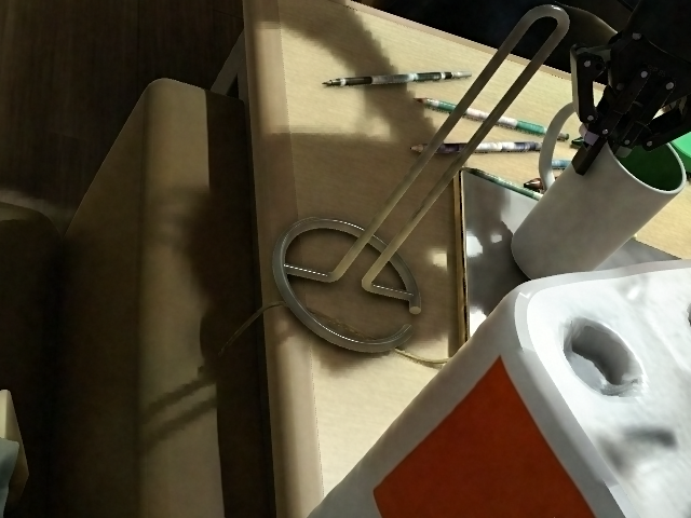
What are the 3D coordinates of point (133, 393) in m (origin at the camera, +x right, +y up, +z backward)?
(-0.168, -0.106, -1.002)

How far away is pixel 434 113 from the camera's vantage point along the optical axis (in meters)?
1.26

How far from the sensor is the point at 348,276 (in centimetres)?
106.2

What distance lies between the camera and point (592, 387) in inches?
26.51

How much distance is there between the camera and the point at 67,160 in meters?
2.06

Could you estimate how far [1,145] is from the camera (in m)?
2.02

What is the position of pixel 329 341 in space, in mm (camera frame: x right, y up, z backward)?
(-12, -65, -1003)

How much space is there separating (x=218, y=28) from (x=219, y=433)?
158.8cm

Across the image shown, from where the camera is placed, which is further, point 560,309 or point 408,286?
point 408,286

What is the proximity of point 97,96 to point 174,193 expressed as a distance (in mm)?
1115

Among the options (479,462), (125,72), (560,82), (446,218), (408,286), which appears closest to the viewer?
(479,462)

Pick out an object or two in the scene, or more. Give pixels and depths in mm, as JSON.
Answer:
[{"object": "black banded pen", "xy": [400, 78], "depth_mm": 1259}, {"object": "teal banded pencil", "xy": [512, 121], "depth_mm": 1300}, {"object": "metal paper towel holder", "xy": [301, 311], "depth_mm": 999}]

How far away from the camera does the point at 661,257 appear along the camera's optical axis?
1.25 metres

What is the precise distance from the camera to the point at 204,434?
984 millimetres

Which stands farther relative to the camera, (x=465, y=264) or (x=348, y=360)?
(x=465, y=264)

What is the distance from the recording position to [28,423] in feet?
3.92

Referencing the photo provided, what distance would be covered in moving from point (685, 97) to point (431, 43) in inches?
14.58

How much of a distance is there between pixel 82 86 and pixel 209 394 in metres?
1.29
